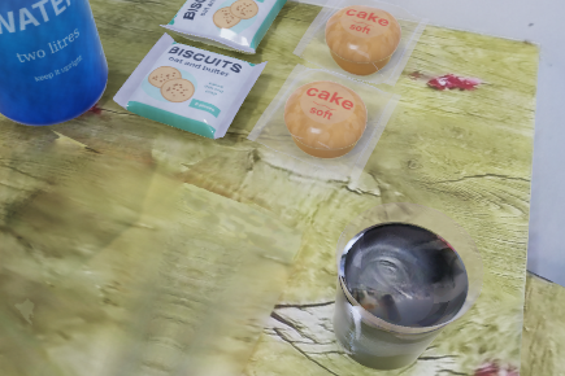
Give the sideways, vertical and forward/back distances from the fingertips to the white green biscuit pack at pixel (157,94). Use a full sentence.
The gripper-frame move from the fingertips to the white green biscuit pack at pixel (157,94) is 3.6 in left, 1.3 in up and 12.7 in forward.

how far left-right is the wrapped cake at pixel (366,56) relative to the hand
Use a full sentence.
The left/right gap between the gripper fingers and the wrapped cake at pixel (366,56) measures 3.2 in right.

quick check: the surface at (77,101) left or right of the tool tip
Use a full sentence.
To center on the surface at (77,101), the arm must translate left.

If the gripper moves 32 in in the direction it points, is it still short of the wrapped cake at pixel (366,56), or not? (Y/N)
N

